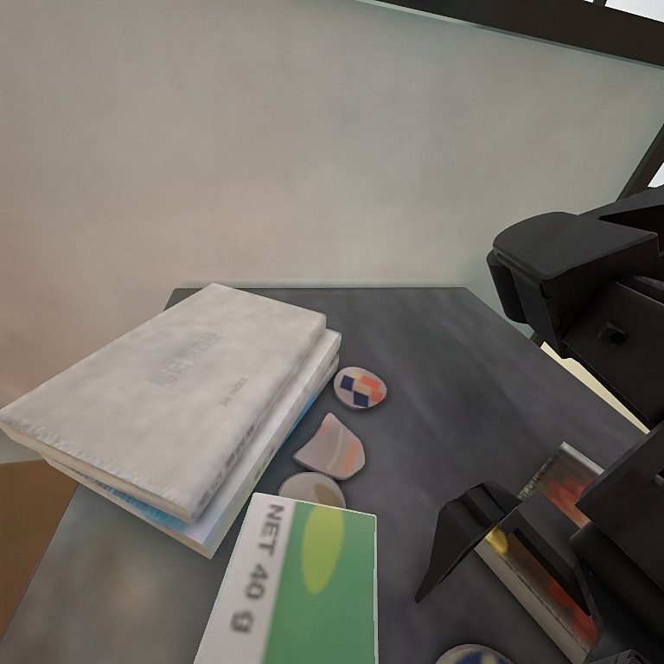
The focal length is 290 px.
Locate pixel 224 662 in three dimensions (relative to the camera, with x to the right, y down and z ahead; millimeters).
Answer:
(-44, 136, 119)

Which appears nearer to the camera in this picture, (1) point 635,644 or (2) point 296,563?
(1) point 635,644

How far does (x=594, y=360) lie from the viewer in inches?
9.00

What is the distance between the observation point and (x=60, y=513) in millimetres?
502

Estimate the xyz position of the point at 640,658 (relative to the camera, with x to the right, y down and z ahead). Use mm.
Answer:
(82, 87, 77)

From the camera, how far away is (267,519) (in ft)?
0.54

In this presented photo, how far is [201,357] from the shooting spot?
261 millimetres

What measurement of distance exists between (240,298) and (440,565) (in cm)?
30.9

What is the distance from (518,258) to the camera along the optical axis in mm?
297

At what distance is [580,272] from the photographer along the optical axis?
241 millimetres

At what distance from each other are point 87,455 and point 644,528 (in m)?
0.28

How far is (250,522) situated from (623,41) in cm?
76.6

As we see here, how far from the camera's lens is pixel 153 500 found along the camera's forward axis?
174mm

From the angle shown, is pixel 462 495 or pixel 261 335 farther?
pixel 261 335

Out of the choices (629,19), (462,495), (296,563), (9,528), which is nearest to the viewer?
(296,563)

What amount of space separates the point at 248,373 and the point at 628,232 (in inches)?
13.37

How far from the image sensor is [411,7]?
1.183 ft
